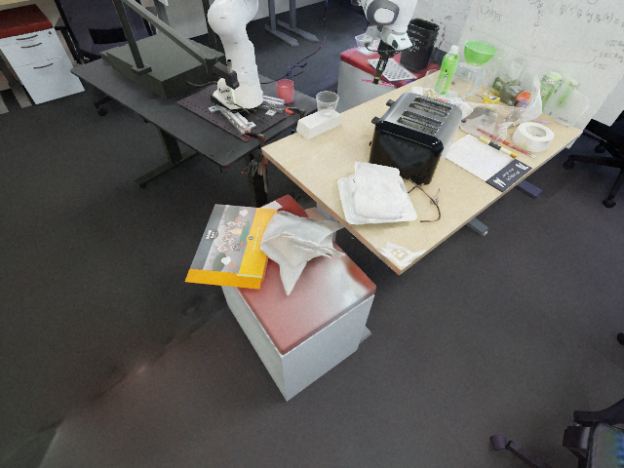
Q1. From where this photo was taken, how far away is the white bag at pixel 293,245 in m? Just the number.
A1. 1.06

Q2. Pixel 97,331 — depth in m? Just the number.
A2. 1.64

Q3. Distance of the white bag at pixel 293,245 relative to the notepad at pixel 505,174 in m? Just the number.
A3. 0.85

